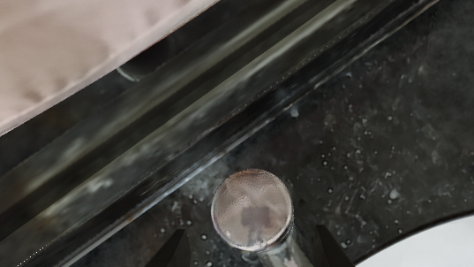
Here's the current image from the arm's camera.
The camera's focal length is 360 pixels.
How far does the camera sit from the chrome tap located at x=252, y=212?
=> Roughly 13.3 cm.
how far is the hand from the point at x=32, y=162 at the finger tips
=> Roughly 8.2 cm.
Work out how far the gripper fingertips are from the point at x=396, y=255.
=> Roughly 23.9 cm.
Exercise: find the lateral displacement from the fingertips to the point at x=310, y=0.
=> Right by 2.5 cm.
